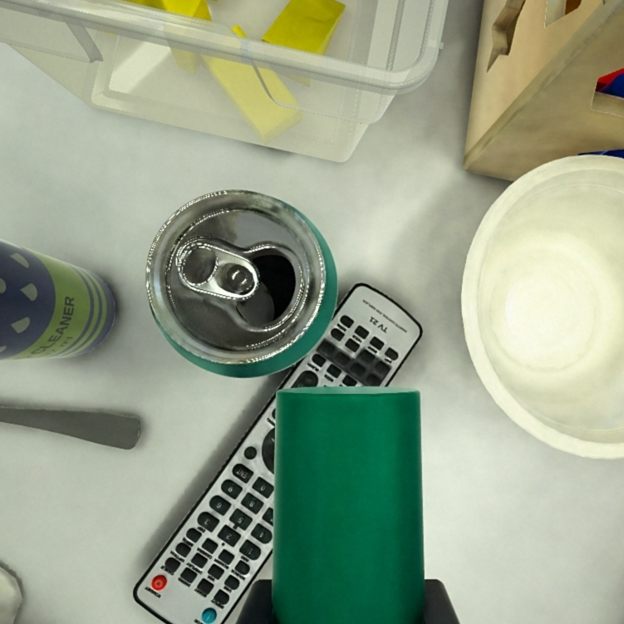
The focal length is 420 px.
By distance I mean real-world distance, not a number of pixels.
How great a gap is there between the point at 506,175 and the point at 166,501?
0.929 ft

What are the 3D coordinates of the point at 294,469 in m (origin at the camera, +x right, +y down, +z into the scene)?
(-0.003, 0.028, 0.074)

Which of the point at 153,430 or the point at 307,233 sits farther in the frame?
the point at 153,430

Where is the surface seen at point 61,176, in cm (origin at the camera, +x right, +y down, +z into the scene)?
(-14.1, -7.8, 25.4)

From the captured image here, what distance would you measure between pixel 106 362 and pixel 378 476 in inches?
8.54

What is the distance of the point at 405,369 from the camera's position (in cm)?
25.1

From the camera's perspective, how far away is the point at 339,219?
257 mm

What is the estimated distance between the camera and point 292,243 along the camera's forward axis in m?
0.14

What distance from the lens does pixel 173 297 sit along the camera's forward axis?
13.2cm

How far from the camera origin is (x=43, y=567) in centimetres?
23.8

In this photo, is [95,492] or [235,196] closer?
[235,196]

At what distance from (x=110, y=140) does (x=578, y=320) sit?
30.7 cm

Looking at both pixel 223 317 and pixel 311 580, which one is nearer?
pixel 311 580

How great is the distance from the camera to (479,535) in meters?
0.24

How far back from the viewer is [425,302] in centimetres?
25.5

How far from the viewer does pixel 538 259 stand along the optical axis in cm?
25.4

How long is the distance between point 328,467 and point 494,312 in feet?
0.70
